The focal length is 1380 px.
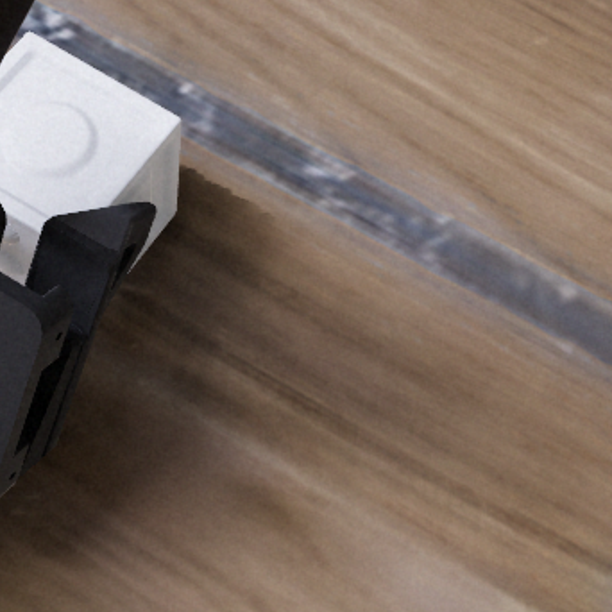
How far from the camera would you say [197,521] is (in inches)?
15.57

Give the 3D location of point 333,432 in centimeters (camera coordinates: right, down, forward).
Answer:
(0.8, 3.7, 41.3)

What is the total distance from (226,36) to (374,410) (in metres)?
0.147

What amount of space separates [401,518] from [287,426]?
4.3 cm

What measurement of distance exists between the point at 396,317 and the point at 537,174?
0.076 metres

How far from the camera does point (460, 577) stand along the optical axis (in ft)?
1.299

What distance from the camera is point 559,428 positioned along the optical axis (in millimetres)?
421

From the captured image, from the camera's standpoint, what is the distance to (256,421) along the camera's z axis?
41.2 cm

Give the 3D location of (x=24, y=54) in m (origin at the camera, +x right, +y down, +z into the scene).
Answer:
(-0.081, -0.072, 0.398)

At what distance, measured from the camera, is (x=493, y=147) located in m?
0.467

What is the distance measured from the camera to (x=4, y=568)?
38.4 centimetres

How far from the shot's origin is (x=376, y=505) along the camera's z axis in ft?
1.323

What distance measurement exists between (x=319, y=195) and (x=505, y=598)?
0.142m

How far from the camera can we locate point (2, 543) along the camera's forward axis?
38.7 centimetres

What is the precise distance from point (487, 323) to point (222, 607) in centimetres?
12.2

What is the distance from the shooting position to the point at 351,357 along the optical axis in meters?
0.425

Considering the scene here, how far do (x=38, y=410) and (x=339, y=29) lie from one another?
7.81 inches

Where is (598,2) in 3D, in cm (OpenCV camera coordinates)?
(10.9, -11.3, 50.3)
